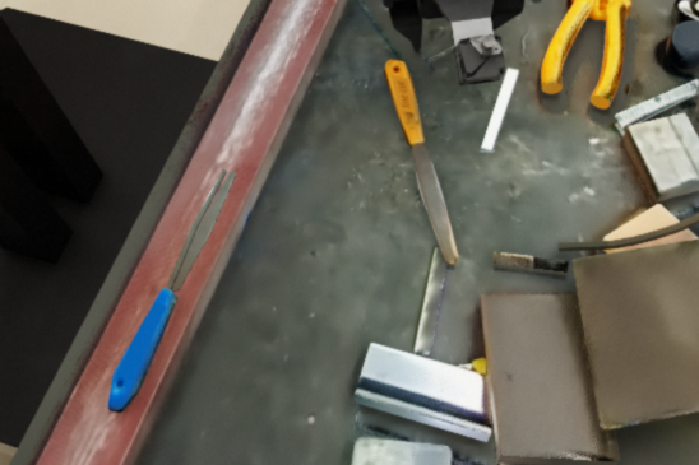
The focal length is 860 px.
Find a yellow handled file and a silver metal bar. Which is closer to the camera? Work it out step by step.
Yellow handled file: pixel (443, 228), depth ≈ 64.2 cm
Silver metal bar: pixel (425, 401), depth ≈ 56.9 cm
Comparison: 56.9 < 64.2
Closer to the camera: silver metal bar
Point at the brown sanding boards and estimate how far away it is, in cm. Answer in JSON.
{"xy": [607, 342], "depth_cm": 56.5}
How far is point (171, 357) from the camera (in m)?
0.58
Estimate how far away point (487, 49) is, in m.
0.51
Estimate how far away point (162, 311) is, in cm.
58.4
